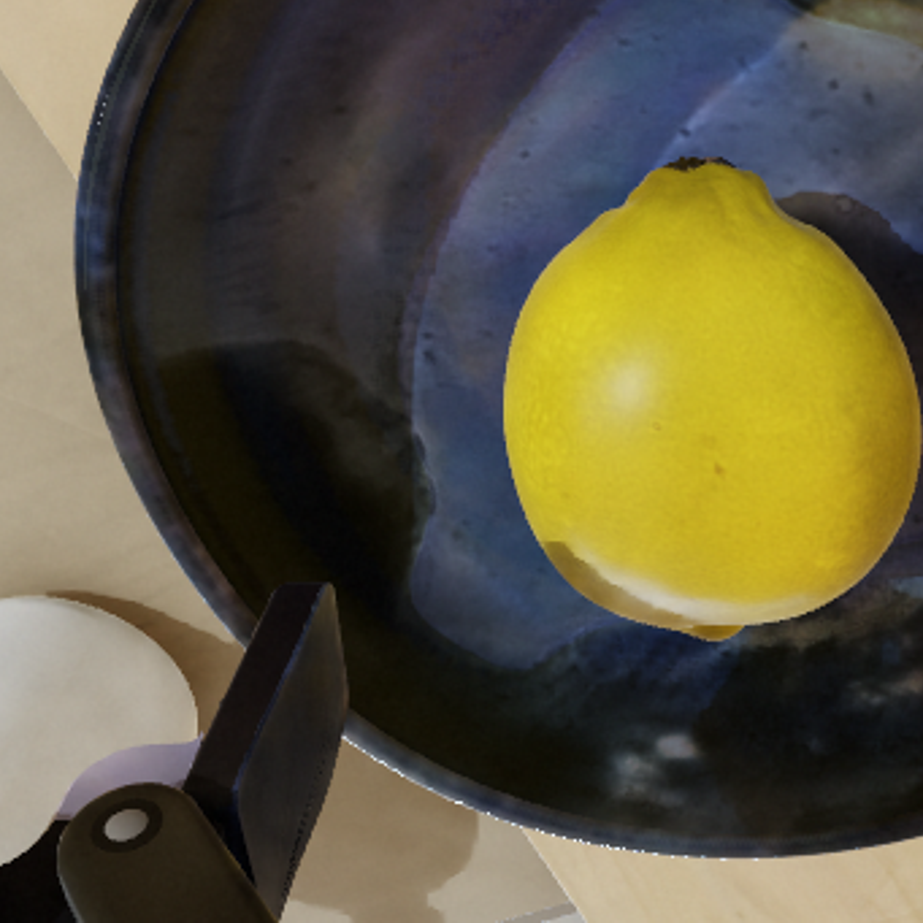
Q: From this photo, how wide is the yellow lemon located at <734, 345>? Say it as you would aloud.
A: six centimetres
Q: How far from the camera would you say the yellow lemon located at <734, 345> is? Say it as you would aloud.
A: fifteen centimetres
